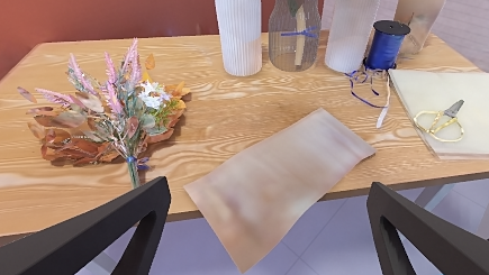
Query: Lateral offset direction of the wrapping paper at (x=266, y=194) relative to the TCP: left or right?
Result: Left
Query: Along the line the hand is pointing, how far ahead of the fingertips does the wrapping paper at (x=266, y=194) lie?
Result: About 8.1 in
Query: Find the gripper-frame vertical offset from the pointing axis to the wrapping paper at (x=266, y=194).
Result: 7.7 in down
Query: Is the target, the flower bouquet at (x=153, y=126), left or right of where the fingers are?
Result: Left
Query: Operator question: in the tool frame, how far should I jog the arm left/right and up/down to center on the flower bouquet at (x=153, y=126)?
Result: 7.8 in left and 4.6 in down
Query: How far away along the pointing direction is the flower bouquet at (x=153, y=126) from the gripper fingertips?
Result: About 11.0 in
